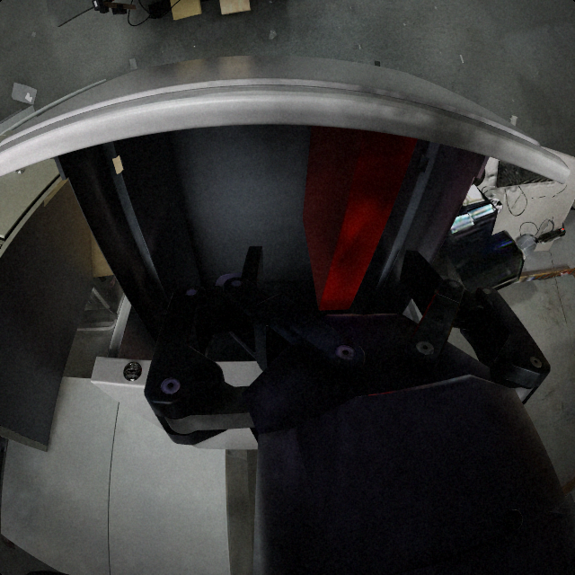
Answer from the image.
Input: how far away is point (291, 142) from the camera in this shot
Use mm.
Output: ~368 mm
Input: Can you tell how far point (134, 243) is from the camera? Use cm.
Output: ~28.2 cm
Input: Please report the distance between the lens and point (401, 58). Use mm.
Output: ~1105 mm
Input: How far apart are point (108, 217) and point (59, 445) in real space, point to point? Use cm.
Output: ~96.2 cm
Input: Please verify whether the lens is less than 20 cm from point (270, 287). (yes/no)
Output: No
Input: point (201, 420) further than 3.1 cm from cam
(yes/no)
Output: Yes
